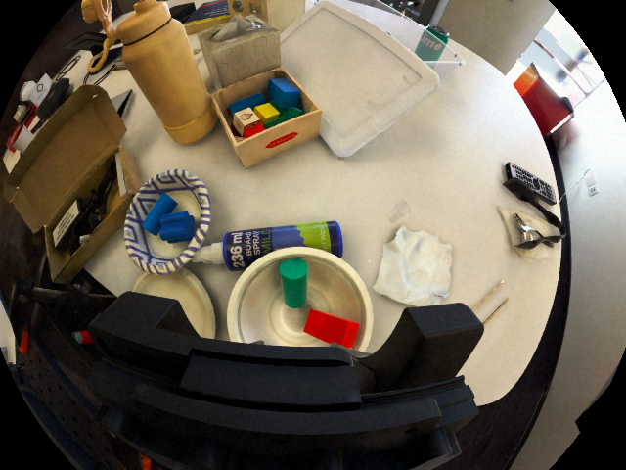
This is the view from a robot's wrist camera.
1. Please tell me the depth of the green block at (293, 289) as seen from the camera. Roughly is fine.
0.23 m
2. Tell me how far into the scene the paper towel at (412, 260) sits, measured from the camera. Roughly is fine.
0.30 m
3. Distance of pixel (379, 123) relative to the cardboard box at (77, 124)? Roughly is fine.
0.52 m
